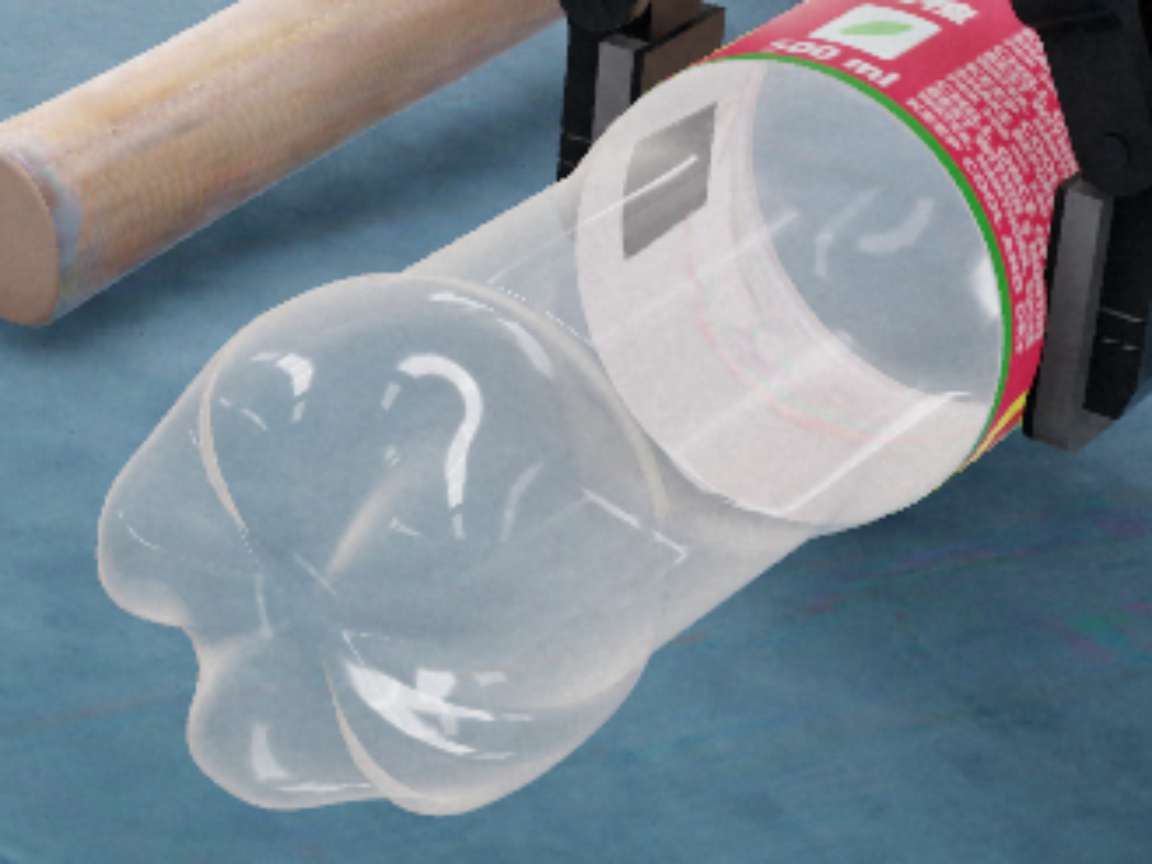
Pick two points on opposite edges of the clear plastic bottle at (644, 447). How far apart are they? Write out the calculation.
Real size ~ 5.3 cm
Endpoints: (508, 212), (731, 596)
Size in the image = sqrt((731 - 508)**2 + (596 - 212)**2) = 444 px
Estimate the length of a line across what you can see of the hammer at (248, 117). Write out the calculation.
Real size ~ 2.4 cm
Endpoints: (195, 28), (283, 177)
Size in the image = sqrt((283 - 195)**2 + (177 - 28)**2) = 173 px
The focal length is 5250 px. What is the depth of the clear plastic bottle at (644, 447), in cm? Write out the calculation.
Depth = focal length * real size / size in the image = 5250 * 5.3 / 444 = 62.7 cm
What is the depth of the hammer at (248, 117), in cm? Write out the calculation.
Depth = focal length * real size / size in the image = 5250 * 2.4 / 173 = 72.8 cm
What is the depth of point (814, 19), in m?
0.680
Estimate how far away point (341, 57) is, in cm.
73.7
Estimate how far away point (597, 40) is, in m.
0.693
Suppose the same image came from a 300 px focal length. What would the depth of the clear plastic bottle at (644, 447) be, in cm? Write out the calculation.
Depth = focal length * real size / size in the image = 300 * 5.3 / 444 = 3.6 cm
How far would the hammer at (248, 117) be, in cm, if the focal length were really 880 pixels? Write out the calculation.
Depth = focal length * real size / size in the image = 880 * 2.4 / 173 = 12.2 cm
